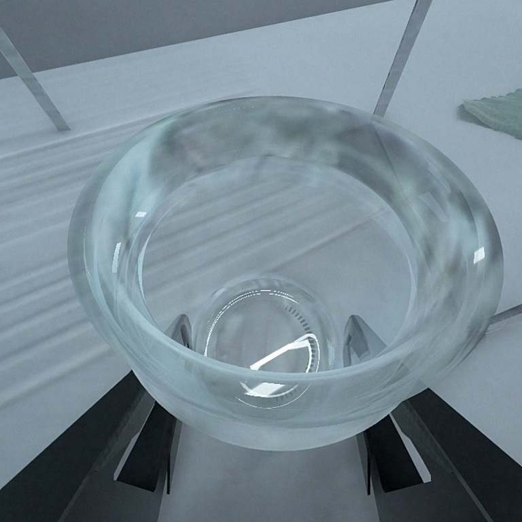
how far to the green cloth near 502,116 from the fingertips
(in cm)

34.0 centimetres

